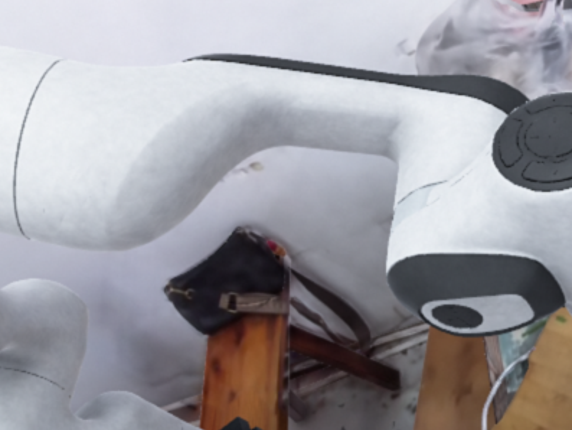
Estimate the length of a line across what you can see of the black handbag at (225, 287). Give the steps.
Real span ≈ 27.3 cm
Edges: (184, 320), (279, 245)
Apparent span = √((279 - 184)² + (320 - 245)²) = 121 px
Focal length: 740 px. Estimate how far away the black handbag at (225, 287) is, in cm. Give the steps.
Distance from the camera = focal length · real span / apparent span = 740 · 27.3 / 121 = 167.0 cm
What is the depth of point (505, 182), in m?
0.388
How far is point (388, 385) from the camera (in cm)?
181.2
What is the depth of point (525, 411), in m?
0.839
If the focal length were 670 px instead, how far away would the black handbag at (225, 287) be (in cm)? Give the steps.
Distance from the camera = focal length · real span / apparent span = 670 · 27.3 / 121 = 151.2 cm
